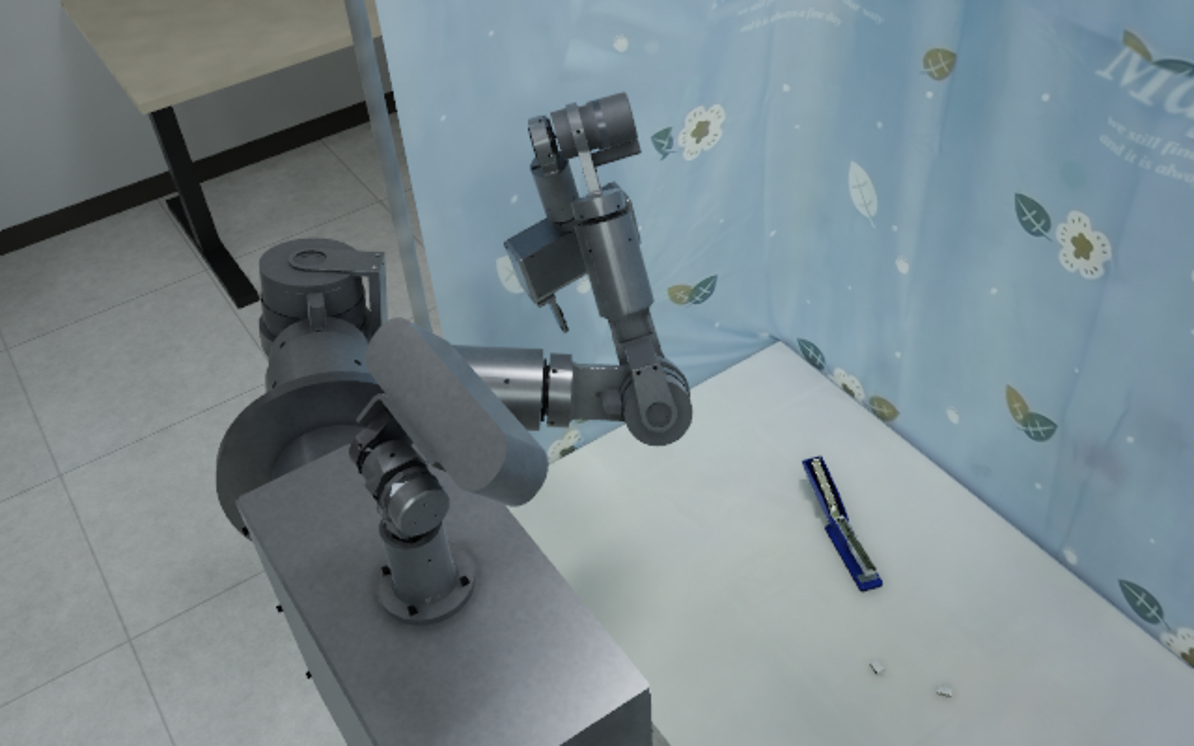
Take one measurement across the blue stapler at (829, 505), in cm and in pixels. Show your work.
Actual size ≈ 22.4 cm
Endpoints: (806, 458), (870, 589)
Size in the image = √((870 - 806)² + (589 - 458)²) = 146 px
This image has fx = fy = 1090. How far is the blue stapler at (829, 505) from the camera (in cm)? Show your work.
Distance from the camera = focal length · actual size / size in the image = 1090 · 22.4 / 146 = 167.2 cm
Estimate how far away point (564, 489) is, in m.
1.710
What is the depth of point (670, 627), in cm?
152.0
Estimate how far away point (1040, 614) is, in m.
1.506
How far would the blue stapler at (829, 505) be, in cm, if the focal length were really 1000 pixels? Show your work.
Distance from the camera = focal length · actual size / size in the image = 1000 · 22.4 / 146 = 153.4 cm
